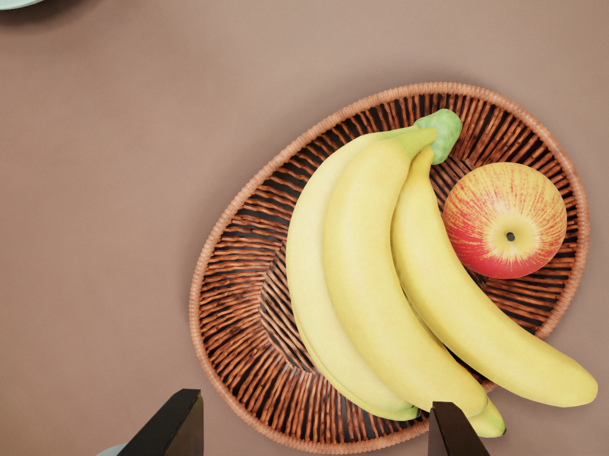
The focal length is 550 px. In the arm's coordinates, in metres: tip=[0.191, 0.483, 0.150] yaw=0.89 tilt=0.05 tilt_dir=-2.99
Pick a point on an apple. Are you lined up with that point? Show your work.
Apple: pixel (531, 212)
Going straight down, the gripper lands at: (340, 299)
Error right in the image ≈ 0.107 m
Error up in the image ≈ 0.049 m
Image right, in the arm's axes = (cos(yaw), sin(yaw)) = (cos(0.89), sin(0.89)) = (0.629, 0.777)
Image up, in the arm's axes = (-sin(yaw), cos(yaw)) = (-0.777, 0.629)
Move = error right × image right + error up × image up = 0.107 × (0.629, 0.777) + 0.049 × (-0.777, 0.629) = (0.029, 0.114) m
Goal = tip + move = (0.191, 0.483) + (0.029, 0.114) = (0.220, 0.597) m
Length of the move = √(0.029² + 0.114²) = 0.118 m
Lined up (within 0.02 m)? 0.118 ≥ 0.02, so no
